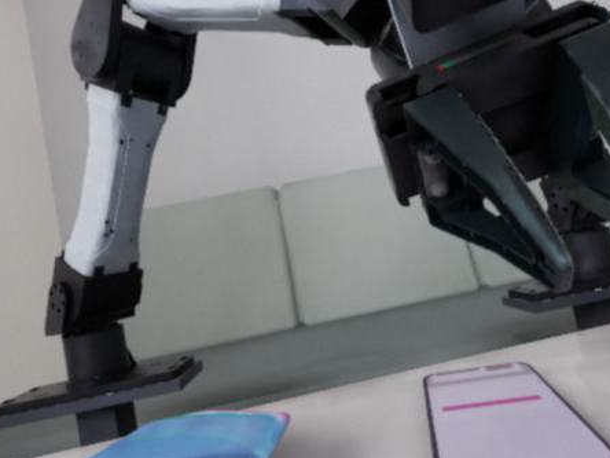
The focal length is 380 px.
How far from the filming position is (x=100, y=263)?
0.432 metres

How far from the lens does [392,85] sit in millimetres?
161

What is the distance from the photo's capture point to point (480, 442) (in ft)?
0.585

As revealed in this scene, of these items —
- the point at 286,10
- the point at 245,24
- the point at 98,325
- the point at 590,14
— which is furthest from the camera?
the point at 98,325

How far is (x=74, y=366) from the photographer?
44.7 cm

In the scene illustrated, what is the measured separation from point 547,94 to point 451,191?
56 millimetres

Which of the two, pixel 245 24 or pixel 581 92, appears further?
pixel 245 24

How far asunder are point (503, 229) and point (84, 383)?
18.44 inches

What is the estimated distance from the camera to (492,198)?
125 mm

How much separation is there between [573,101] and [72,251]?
46.9 cm

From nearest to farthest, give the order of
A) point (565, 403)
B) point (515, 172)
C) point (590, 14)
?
point (515, 172)
point (590, 14)
point (565, 403)

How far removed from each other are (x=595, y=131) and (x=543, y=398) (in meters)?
0.149

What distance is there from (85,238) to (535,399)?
17.17 inches

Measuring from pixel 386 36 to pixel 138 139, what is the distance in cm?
30.6

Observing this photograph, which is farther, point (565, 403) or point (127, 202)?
point (127, 202)

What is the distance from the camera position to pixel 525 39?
0.142 metres

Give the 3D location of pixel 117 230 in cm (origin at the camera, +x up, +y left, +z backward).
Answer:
(-0.2, 20.0, -43.2)

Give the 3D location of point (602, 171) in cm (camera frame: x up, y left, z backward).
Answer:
(2.4, -12.4, -14.7)

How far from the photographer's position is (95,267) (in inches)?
16.87

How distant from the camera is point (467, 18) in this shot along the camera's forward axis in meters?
0.154

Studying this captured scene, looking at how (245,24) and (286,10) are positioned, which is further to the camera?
(245,24)

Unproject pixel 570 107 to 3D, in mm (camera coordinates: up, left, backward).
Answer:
(47, -103, -138)

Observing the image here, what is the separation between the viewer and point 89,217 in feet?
1.404
